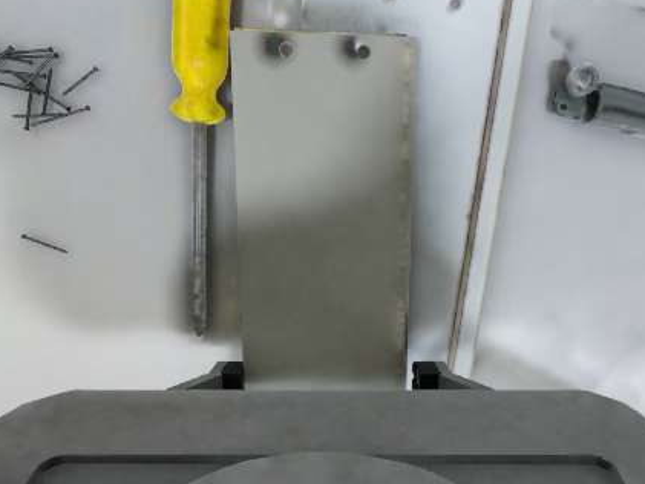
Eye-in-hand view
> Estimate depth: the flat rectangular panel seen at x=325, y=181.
approx. 171 mm
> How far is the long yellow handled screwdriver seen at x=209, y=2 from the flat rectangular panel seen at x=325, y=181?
approx. 93 mm
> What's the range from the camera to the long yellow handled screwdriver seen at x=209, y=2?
approx. 178 mm
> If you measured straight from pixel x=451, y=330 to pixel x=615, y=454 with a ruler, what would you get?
approx. 111 mm
